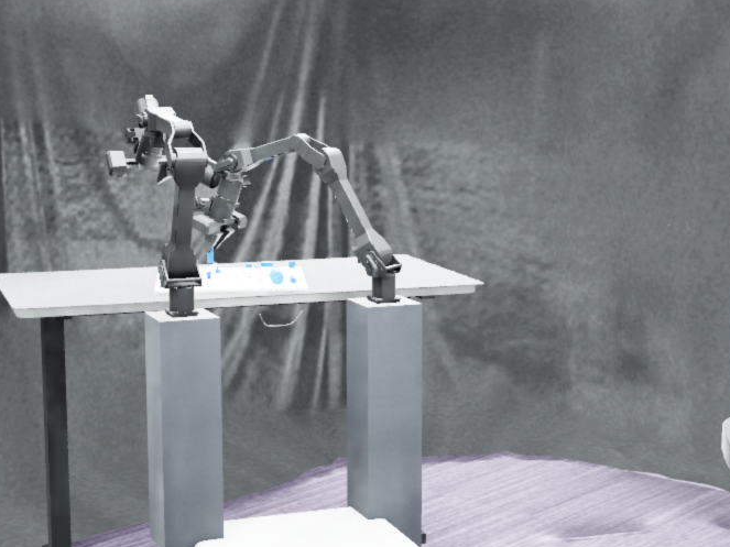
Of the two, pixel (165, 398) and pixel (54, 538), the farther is pixel (54, 538).
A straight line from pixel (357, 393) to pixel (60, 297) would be 0.76 metres long.
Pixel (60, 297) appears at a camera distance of 3.67 metres.
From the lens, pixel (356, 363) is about 3.62 metres away.
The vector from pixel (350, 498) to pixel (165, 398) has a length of 0.60 metres.
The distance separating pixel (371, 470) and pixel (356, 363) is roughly 0.26 metres.
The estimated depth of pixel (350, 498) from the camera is 3.71 metres.
